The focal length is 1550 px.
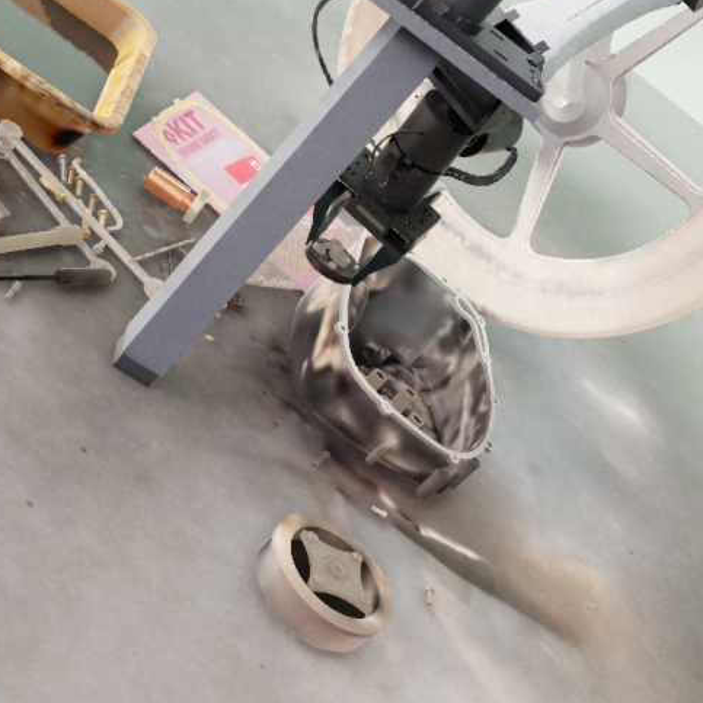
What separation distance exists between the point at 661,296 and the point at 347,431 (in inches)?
19.00

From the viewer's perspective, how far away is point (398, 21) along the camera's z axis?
115.6 cm

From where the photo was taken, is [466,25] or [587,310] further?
[587,310]

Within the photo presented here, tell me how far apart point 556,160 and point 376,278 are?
308mm

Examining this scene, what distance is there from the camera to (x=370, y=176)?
1.41 metres

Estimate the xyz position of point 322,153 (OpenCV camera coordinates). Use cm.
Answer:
(-2.3, -15.8, 123.8)

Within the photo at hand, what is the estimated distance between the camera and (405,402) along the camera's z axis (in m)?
1.59

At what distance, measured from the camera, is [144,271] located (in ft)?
4.89

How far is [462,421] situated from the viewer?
1.64 meters

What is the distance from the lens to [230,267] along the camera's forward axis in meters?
1.30

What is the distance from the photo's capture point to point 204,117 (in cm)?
182.8

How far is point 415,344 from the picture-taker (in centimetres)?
172.6

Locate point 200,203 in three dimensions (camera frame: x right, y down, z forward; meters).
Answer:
(-0.156, -0.153, 1.602)

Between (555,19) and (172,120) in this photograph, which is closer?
(555,19)

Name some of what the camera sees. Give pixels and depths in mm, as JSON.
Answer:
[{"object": "round metal component", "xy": [309, 552], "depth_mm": 1283}, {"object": "screwdriver", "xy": [90, 274], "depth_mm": 1406}]

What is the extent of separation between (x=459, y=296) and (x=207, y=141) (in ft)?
1.16

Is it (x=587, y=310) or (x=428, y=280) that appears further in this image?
(x=587, y=310)

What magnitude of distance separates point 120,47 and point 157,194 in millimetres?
210
